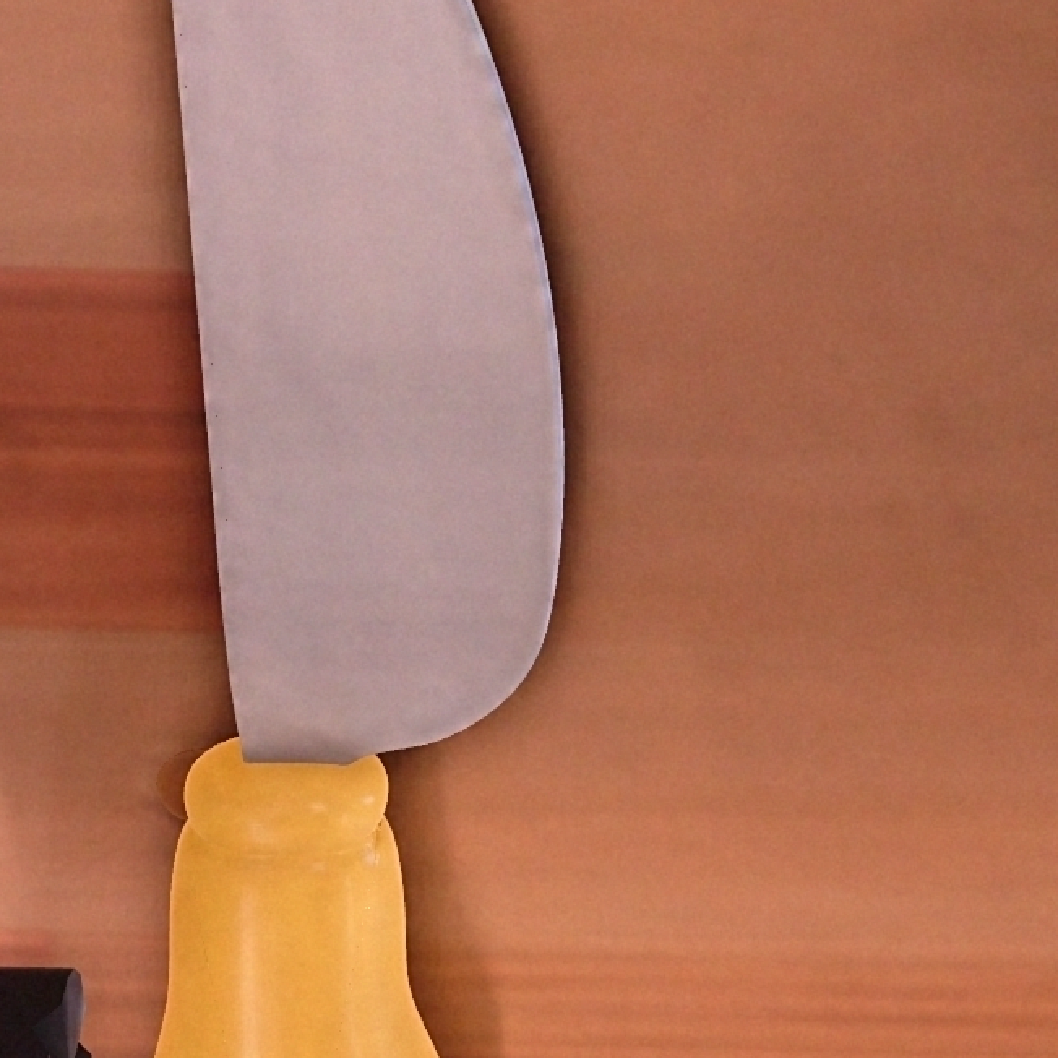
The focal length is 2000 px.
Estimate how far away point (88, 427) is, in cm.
14.3
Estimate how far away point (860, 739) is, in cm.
15.7
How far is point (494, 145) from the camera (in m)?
0.13
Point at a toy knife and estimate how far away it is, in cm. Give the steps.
Location: (336, 560)
Edges: (214, 505), (563, 511)
Span in pixels = √((563 − 214)² + (511 − 505)²) = 349 px
True span ≈ 2.4 cm
Depth = focal length × true span / span in pixels = 2000 × 2.4 / 349 = 13.8 cm
